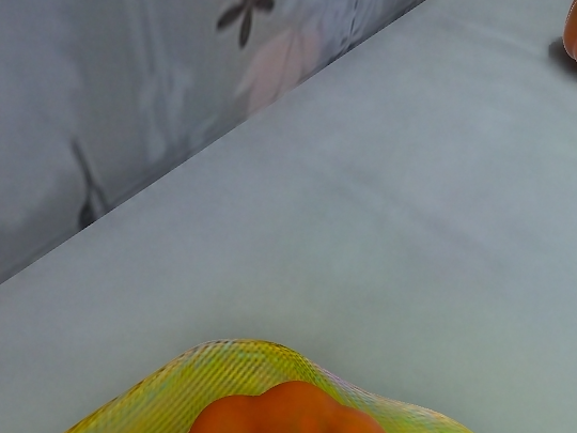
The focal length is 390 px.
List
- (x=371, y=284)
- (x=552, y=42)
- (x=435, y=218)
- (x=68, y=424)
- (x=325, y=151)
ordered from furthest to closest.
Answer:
1. (x=552, y=42)
2. (x=325, y=151)
3. (x=435, y=218)
4. (x=371, y=284)
5. (x=68, y=424)

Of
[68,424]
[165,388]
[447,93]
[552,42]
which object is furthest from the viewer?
[552,42]

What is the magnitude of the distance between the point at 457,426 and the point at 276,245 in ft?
0.360

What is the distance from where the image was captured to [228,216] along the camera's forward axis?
0.669 feet

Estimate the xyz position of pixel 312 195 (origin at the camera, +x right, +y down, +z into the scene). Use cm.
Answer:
(1.3, -1.2, 21.6)

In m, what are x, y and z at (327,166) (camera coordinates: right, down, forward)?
(0.023, -0.029, 0.231)

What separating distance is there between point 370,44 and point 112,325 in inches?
11.06

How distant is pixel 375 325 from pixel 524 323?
0.066 m

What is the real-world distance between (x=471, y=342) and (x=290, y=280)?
3.26 inches

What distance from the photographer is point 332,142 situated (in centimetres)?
24.4

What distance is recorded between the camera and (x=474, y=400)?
0.504 ft

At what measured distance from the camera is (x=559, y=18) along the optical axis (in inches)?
14.13

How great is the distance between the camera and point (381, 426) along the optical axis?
0.104m

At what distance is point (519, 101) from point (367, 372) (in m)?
0.228

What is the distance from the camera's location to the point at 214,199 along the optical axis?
0.211 meters

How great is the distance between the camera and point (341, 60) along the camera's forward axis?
30.3 cm

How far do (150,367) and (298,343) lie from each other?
0.062m

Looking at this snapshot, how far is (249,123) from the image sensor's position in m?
0.252

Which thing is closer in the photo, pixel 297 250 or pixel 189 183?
pixel 297 250

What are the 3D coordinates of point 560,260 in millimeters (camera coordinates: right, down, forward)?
(134, 22, 198)

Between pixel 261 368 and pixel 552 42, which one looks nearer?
pixel 261 368

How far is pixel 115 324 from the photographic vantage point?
0.537 ft

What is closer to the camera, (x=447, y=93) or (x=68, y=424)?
(x=68, y=424)
